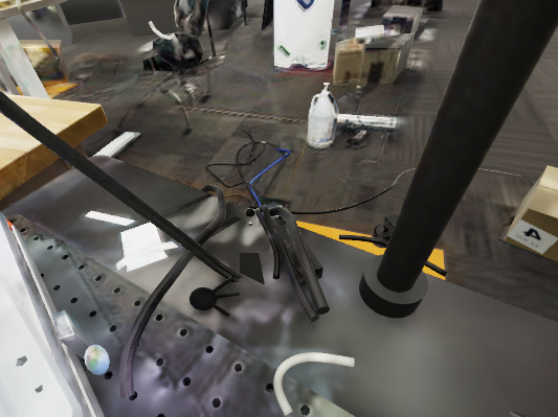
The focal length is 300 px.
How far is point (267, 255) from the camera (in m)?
0.291
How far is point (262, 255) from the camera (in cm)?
29.2
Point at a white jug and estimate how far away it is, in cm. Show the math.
Position in the image: (325, 117)
Edge pixels: (308, 111), (338, 115)
Size in pixels = √((338 − 308)² + (115 − 111)²) = 30 px
Physical size ≈ 16.4 cm
Depth = focal length × physical size ÷ size in pixels = 300 × 16.4 ÷ 30 = 164.0 cm
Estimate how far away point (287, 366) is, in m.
0.205
